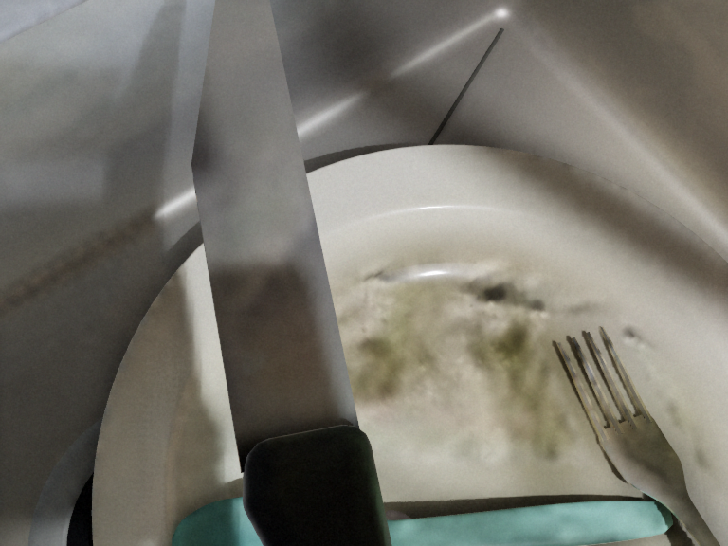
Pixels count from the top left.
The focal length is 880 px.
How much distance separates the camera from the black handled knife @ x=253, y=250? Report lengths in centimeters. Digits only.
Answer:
17.5
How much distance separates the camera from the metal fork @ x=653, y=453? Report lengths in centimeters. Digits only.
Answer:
34.0
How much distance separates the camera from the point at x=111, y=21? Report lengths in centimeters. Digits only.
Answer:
27.5
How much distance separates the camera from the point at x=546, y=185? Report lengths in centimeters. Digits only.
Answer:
36.6
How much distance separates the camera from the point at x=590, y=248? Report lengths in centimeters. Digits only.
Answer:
36.2
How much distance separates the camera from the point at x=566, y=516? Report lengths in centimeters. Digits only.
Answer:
32.4
